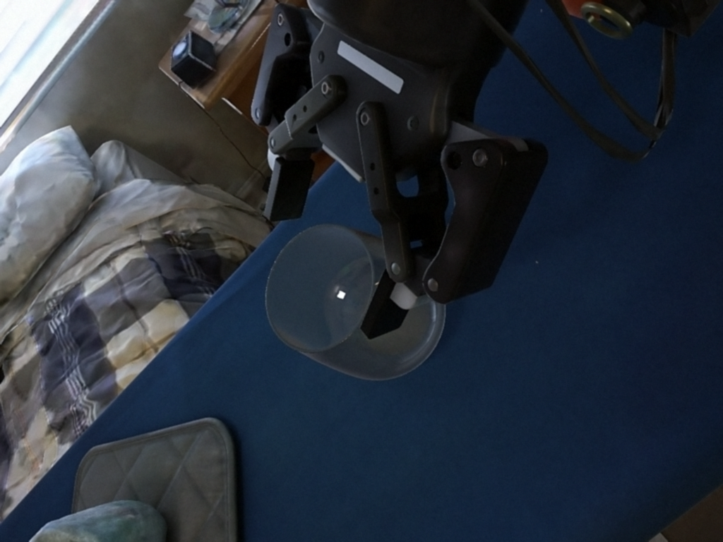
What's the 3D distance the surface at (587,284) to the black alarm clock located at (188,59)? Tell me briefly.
Straight line: 1.091 metres.

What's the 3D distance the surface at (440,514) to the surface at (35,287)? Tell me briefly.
Straight line: 1.148 metres.

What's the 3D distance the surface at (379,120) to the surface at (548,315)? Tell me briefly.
Straight line: 0.178 metres.

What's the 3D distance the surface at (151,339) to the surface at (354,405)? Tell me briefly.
Straight line: 0.612 metres.

